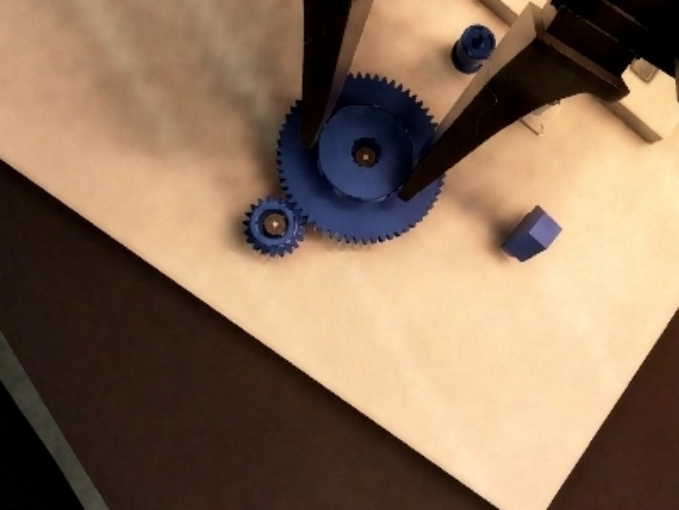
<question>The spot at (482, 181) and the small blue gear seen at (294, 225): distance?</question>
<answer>8 cm</answer>
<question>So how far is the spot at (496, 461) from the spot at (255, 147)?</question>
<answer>15 cm</answer>
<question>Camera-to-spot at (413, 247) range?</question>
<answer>22 cm</answer>
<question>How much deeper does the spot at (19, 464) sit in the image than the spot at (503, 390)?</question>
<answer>73 cm</answer>
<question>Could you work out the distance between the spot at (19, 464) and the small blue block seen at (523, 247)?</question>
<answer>100 cm</answer>
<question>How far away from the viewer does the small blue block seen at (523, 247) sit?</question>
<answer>20 cm</answer>
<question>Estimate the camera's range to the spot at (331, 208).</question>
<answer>20 cm</answer>
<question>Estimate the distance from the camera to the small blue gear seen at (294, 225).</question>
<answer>19 cm</answer>
